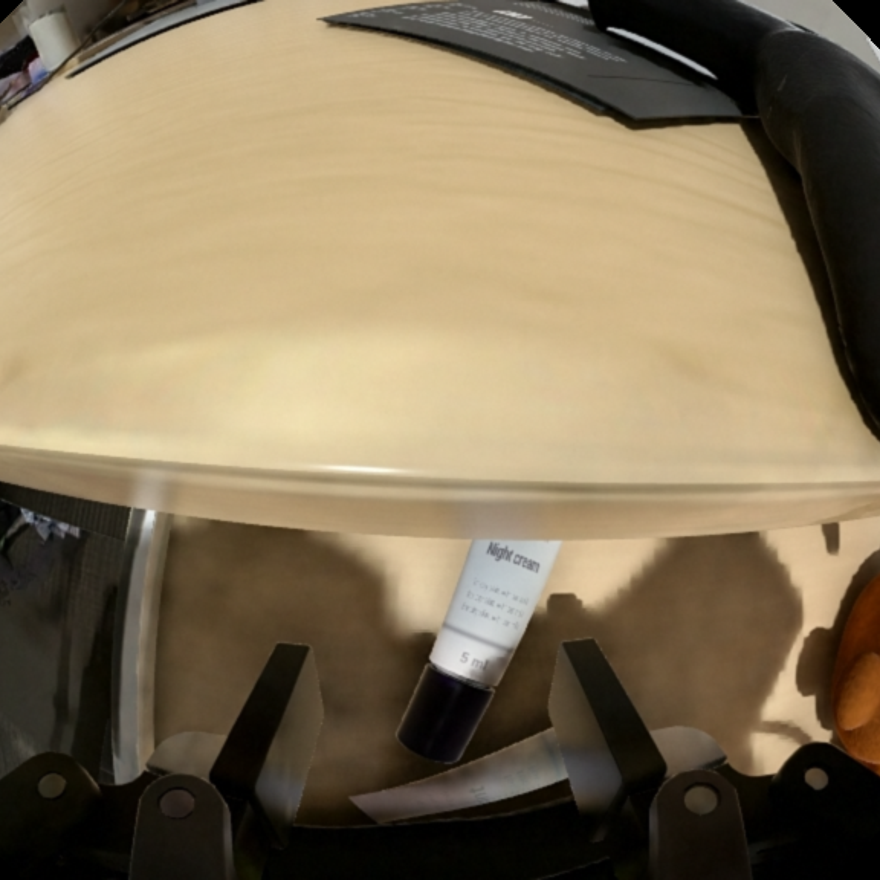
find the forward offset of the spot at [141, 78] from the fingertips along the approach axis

I'd say 0.040 m.

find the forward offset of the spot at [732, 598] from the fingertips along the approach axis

I'd say 0.024 m.

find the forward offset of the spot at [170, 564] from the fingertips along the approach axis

I'd say 0.031 m.

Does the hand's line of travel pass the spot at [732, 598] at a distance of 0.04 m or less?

No

